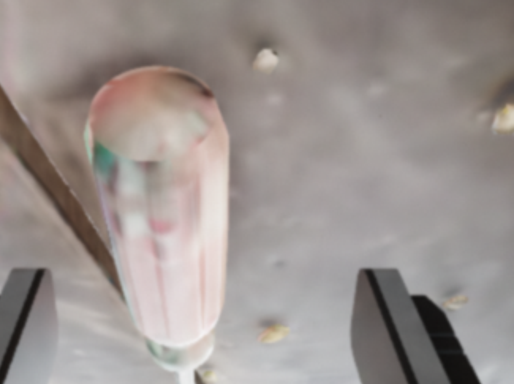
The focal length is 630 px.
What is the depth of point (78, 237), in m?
0.158
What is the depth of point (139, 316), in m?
0.134
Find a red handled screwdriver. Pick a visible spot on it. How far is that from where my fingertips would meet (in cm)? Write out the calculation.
Where the fingertips would meet: pixel (204, 306), depth ~ 13.0 cm
Red handled screwdriver: pixel (176, 212), depth ~ 10.0 cm
Forward = object depth - fingertip depth = 10.0 - 13.0 = -3.0 cm
Right of the fingertips ~ -0.5 cm
Down from the fingertips ~ -2.3 cm
Straight-line distance = sqrt(forward**2 + right**2 + down**2) = sqrt((-3.0)**2 + (-0.5)**2 + (-2.3)**2) = 3.8 cm
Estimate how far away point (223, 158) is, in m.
0.100
